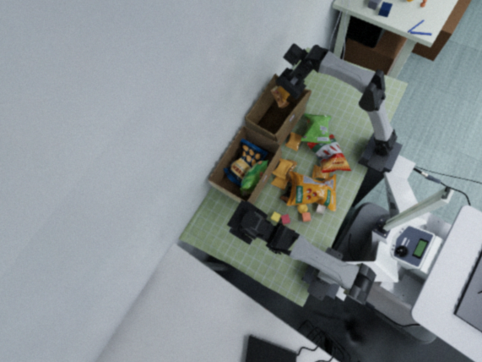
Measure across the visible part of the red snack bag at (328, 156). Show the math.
True span ≈ 11.7 cm
Endpoints: (319, 161), (341, 150)
Span in pixels = √((341 − 319)² + (161 − 150)²) = 25 px
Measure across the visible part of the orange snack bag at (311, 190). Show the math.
True span ≈ 20.6 cm
Endpoints: (291, 189), (335, 192)
Span in pixels = √((335 − 291)² + (192 − 189)²) = 44 px
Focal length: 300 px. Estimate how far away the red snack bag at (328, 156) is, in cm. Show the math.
Depth = focal length × true span / span in pixels = 300 × 11.7 / 25 = 140.4 cm
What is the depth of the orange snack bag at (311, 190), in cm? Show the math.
Depth = focal length × true span / span in pixels = 300 × 20.6 / 44 = 140.5 cm
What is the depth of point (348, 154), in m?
1.457
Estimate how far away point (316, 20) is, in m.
1.701
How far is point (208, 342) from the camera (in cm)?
119.3
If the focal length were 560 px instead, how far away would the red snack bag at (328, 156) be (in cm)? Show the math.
Depth = focal length × true span / span in pixels = 560 × 11.7 / 25 = 262.1 cm
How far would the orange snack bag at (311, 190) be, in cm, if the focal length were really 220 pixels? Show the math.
Depth = focal length × true span / span in pixels = 220 × 20.6 / 44 = 103.0 cm
